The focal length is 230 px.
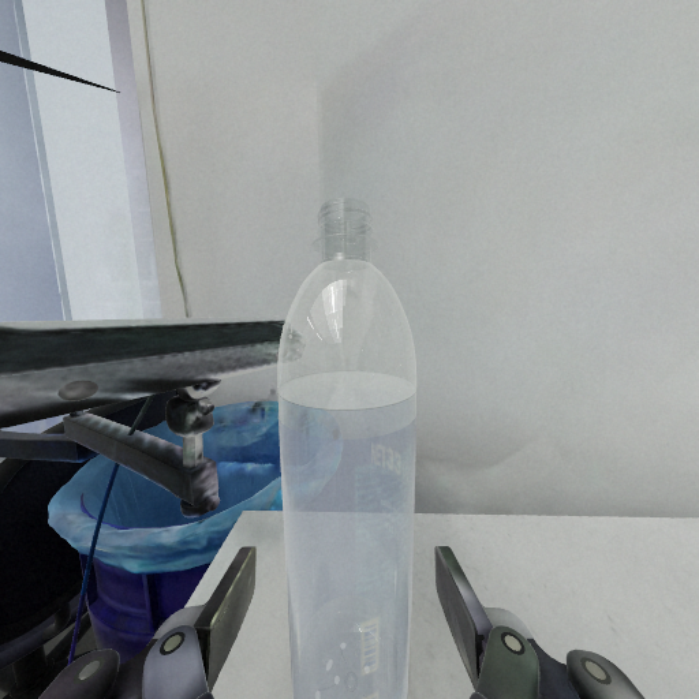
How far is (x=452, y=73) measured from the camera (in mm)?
475

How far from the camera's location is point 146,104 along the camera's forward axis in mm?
804

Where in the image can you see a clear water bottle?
(367, 418)

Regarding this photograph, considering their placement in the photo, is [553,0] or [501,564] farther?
[553,0]

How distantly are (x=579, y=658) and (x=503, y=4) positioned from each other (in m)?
0.793

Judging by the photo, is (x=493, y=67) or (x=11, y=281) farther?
(x=11, y=281)

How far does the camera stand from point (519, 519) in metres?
0.276

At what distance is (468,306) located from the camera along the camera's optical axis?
49.5cm

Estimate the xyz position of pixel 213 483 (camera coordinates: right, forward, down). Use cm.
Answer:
(-11.1, 19.1, 11.0)

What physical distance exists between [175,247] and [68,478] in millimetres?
736

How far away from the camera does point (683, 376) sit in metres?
0.309

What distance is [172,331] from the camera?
0.154 m

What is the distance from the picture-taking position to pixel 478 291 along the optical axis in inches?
18.84

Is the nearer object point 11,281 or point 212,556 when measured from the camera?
point 212,556

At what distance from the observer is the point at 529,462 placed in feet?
1.452

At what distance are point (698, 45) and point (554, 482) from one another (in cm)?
61.7

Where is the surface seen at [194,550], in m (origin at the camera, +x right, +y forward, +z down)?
(-0.209, 0.315, 0.271)

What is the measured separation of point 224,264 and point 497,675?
1.019 meters
